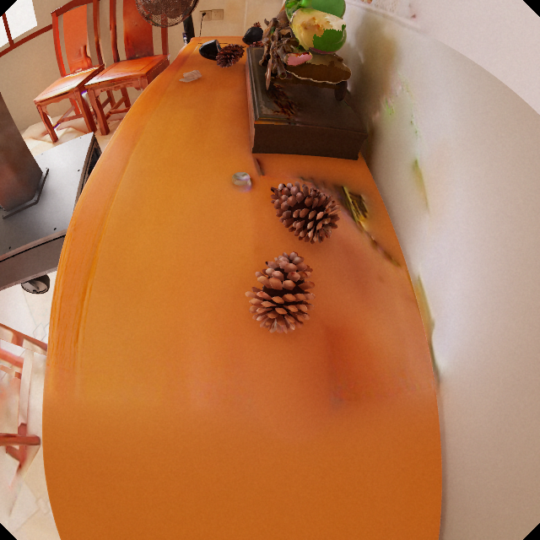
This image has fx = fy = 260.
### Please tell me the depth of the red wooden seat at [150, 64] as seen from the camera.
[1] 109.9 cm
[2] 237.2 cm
[1] 109.9 cm

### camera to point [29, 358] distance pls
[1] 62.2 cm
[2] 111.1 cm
[1] 62.2 cm

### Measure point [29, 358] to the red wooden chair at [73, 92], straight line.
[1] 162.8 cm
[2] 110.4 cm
[1] 162.8 cm

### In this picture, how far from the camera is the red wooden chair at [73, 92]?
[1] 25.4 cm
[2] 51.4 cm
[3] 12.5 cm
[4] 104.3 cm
[4] 104.3 cm

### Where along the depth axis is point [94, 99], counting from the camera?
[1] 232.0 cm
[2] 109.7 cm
[2] 109.7 cm

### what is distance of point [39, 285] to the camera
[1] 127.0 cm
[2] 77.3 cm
[2] 77.3 cm

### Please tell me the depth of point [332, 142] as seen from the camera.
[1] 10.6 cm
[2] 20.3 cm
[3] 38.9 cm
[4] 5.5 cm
[3] 38.9 cm

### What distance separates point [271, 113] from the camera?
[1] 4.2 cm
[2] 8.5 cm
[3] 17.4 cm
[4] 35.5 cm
[4] 35.5 cm

